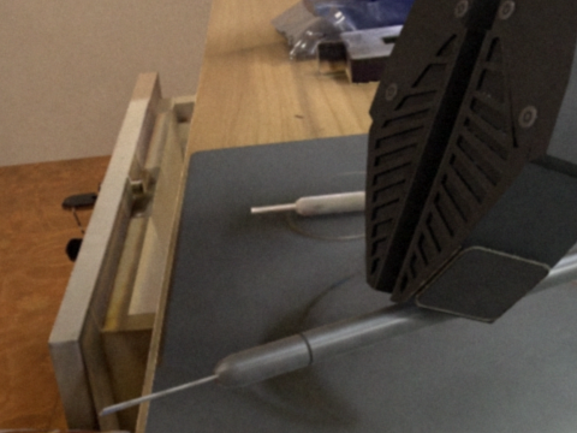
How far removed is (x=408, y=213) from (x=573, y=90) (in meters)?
0.050

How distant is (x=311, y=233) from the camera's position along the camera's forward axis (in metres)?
0.337

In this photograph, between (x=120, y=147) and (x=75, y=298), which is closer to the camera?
(x=75, y=298)

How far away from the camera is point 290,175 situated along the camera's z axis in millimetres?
394

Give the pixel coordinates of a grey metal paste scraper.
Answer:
[334,343]

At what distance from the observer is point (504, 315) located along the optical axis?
0.901 feet

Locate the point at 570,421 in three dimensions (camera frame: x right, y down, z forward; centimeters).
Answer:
(7.4, 5.4, 22.7)

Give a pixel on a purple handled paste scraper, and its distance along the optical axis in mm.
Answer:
[310,209], 347 mm

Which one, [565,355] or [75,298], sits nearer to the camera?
[565,355]

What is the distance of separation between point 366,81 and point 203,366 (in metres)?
0.294

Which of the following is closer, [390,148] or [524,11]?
[524,11]

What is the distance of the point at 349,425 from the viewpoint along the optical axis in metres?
0.231

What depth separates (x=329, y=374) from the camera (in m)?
0.253

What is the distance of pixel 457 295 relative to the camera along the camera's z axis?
0.189m

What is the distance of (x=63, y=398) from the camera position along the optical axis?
1.185ft

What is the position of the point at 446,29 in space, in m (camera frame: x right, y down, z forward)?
(0.037, -0.045, 0.201)

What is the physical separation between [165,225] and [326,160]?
0.195 meters

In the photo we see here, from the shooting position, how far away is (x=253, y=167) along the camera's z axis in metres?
0.407

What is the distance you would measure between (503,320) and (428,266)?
9.8cm
